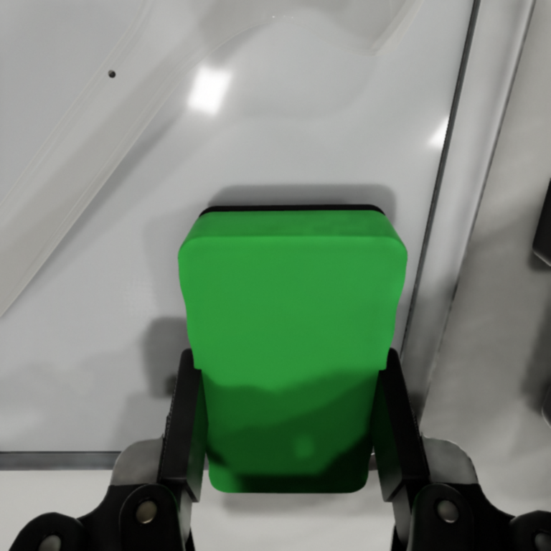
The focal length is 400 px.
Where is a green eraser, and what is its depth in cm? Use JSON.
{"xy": [250, 288], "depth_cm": 9.8}
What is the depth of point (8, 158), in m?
0.113
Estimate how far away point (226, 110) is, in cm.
10.7
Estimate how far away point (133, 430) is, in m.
0.172
